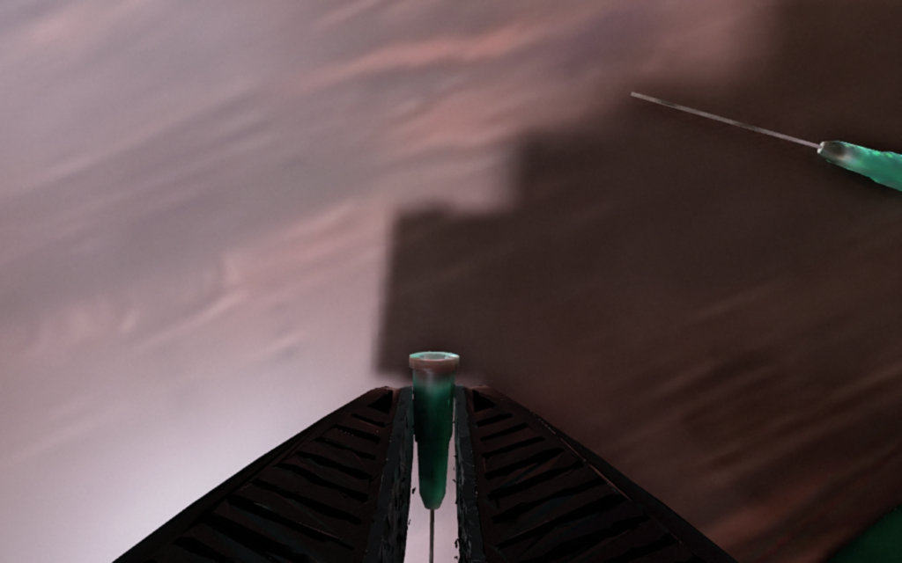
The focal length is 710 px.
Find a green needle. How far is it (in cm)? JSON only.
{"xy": [432, 461], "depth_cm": 9.5}
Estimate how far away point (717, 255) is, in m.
0.126
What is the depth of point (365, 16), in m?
0.124
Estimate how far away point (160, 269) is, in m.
0.127
